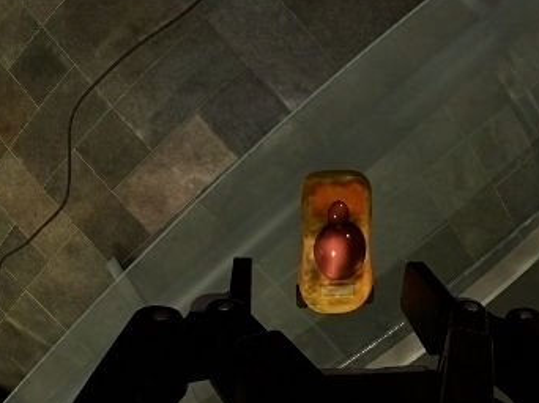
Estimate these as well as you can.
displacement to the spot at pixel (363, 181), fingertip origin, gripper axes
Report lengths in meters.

0.021 m to the right / 0.031 m up / 0.033 m forward

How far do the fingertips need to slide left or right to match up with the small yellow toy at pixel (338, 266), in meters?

0.009 m to the right

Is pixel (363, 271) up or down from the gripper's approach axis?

down

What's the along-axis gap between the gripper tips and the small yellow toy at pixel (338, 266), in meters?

~0.023 m

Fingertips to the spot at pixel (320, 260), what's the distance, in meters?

~0.028 m

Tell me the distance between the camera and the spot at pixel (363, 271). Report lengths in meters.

~0.205 m

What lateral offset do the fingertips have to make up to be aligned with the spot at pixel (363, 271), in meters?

0.024 m to the right

